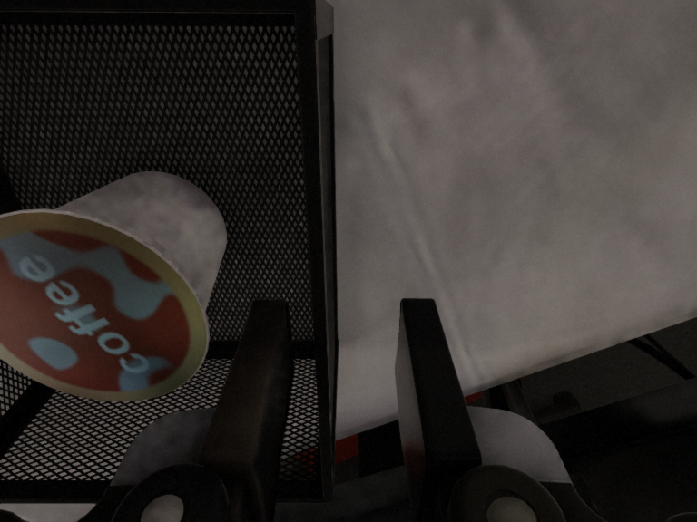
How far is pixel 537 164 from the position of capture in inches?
4.54

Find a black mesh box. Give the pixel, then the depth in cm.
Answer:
[25,409], 12.5 cm

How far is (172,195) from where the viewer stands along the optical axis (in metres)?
0.101

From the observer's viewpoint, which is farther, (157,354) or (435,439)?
(157,354)

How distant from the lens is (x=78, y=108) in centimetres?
10.5

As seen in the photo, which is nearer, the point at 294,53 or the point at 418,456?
the point at 418,456

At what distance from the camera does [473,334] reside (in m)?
0.148

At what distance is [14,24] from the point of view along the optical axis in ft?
0.300

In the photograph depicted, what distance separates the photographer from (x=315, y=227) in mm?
61

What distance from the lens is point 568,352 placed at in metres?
0.154

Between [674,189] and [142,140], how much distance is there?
0.511 ft

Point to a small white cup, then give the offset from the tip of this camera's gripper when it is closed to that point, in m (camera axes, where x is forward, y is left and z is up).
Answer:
(98, 290), offset (-0.008, 0.049, 0.011)

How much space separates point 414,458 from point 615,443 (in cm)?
16.7

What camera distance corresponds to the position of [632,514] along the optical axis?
0.205 metres

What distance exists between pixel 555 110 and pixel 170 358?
0.116 m

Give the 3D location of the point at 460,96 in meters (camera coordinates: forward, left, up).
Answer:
(0.106, -0.030, 0.044)

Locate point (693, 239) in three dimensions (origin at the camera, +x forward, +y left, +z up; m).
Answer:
(0.129, -0.112, 0.007)

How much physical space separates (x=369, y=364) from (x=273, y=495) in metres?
0.090

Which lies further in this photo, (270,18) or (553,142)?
(553,142)
